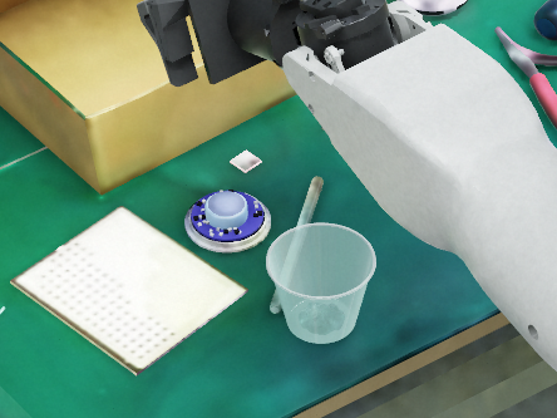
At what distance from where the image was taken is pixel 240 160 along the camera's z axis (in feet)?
9.350

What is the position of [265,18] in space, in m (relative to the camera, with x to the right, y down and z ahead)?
(-0.009, -0.128, 2.587)

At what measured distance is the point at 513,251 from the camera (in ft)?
7.804

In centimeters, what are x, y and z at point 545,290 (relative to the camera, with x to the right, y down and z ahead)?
(16.3, 5.0, 235.9)

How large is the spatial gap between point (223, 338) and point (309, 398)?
0.278ft

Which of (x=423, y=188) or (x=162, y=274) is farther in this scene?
(x=162, y=274)

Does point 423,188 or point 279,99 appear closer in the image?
point 423,188

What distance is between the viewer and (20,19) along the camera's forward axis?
9.752 feet

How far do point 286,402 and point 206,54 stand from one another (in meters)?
0.248

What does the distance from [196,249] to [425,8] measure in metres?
0.306

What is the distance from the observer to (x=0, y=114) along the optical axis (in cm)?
289.4

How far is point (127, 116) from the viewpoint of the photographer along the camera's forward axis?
9.199 feet

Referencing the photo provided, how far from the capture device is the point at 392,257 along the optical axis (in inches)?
109.23

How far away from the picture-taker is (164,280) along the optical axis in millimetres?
2755

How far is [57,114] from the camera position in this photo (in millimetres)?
2817

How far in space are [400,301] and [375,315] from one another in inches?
0.90

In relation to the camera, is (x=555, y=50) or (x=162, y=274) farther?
(x=555, y=50)
